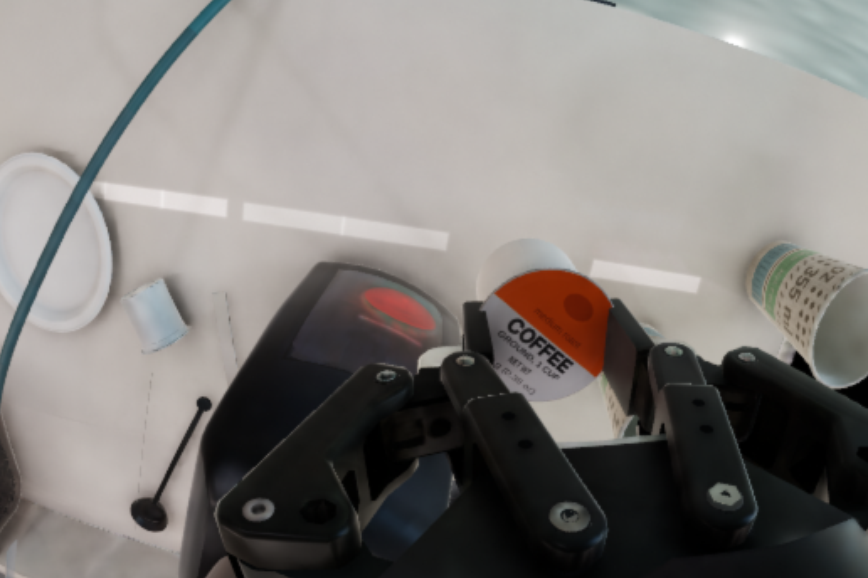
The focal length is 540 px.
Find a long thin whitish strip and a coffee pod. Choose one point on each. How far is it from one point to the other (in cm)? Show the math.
Long thin whitish strip: at (219, 311), depth ≈ 39.3 cm
Coffee pod: at (539, 358), depth ≈ 16.3 cm
Gap across the image ≈ 20.9 cm
Depth gap = 39.3 − 16.3 = 23.0 cm
Straight-line distance = √(gap across the image² + depth gap²) = √(20.9² + 23.0²) = 31.1 cm
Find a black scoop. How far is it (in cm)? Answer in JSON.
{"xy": [147, 518], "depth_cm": 46.3}
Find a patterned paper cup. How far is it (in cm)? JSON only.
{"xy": [828, 313], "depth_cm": 36.2}
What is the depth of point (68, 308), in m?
0.388
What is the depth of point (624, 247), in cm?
38.8
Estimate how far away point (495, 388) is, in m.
0.112
